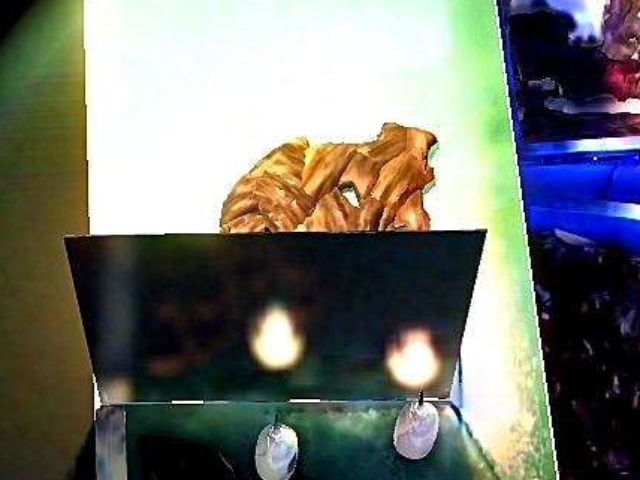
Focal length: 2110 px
[request] Relative to the dark divider panel at pixel <254, 292>, how far back does the blue supply bin at pixel <577, 226> sit (cm)?
[reply] 64 cm.
[request] What's the camera's distance to the point at <444, 359> (cm)?
[reply] 194 cm.
[request] Depth reading at the point at <331, 174> (cm)?
[reply] 213 cm.
[request] Please determine how far apart the point at <75, 382> and the blue supply bin at pixel <577, 226> are. (Unit: cm)
[reply] 67 cm.
